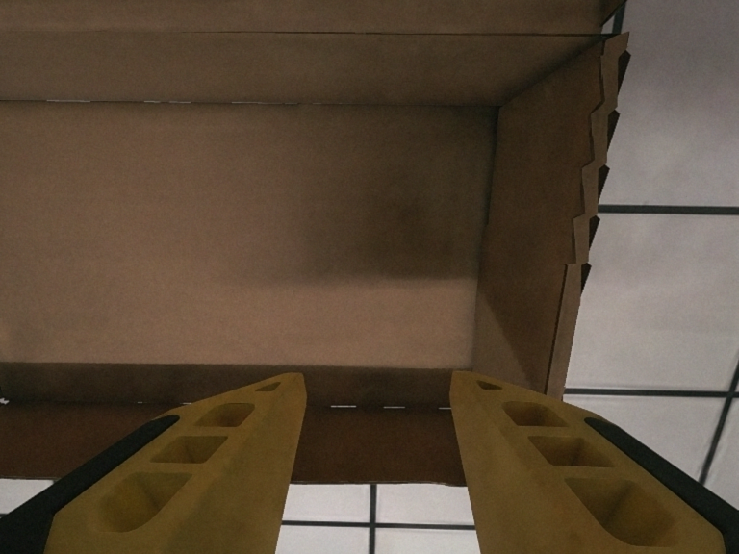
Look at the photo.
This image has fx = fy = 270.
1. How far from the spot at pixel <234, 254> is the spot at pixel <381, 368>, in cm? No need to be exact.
The Euclidean distance from the spot at pixel <381, 368> to the spot at pixel <234, 254> measures 10 cm.
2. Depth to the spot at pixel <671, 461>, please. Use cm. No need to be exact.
From the viewpoint of this photo, the spot at pixel <671, 461> is 16 cm away.
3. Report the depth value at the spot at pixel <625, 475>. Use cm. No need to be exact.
In this image, the depth of the spot at pixel <625, 475> is roughly 4 cm.
